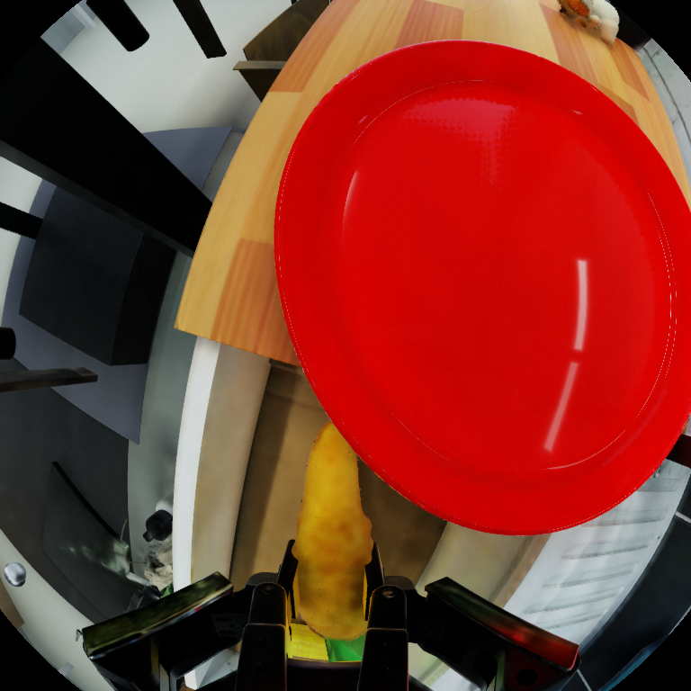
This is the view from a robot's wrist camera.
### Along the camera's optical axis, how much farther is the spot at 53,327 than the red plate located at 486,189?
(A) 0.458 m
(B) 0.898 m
(A) 0.458 m

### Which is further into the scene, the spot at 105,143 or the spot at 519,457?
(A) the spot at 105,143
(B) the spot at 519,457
(A) the spot at 105,143

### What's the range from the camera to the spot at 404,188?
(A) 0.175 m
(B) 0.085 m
(B) 0.085 m

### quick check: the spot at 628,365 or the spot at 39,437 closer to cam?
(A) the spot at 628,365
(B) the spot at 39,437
(A) the spot at 628,365

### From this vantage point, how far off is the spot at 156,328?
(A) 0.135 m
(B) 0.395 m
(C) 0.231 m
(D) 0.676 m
(D) 0.676 m

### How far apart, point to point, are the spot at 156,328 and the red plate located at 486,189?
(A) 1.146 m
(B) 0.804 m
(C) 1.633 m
(B) 0.804 m

